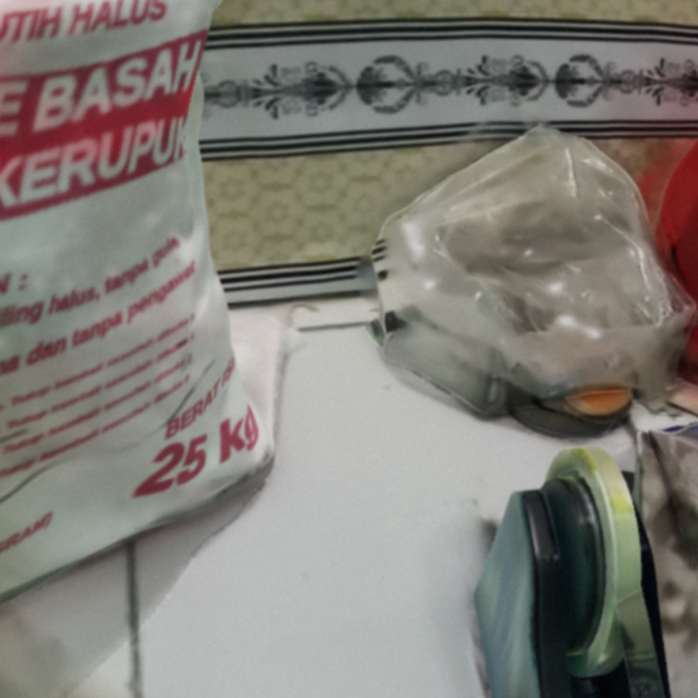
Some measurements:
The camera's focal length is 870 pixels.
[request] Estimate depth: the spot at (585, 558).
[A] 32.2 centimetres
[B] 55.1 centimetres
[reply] A
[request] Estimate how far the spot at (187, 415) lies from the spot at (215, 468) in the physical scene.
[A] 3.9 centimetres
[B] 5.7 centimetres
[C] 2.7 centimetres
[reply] B
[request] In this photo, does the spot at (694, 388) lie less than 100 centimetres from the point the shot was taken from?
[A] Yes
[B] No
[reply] A
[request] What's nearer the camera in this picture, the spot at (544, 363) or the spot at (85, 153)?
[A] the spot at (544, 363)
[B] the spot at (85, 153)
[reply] B
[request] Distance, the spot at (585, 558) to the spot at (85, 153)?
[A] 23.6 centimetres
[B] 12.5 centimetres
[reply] A
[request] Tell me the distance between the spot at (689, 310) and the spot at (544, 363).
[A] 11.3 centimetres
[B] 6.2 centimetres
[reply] A
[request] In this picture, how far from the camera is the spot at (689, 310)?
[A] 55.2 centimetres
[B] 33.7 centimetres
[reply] A
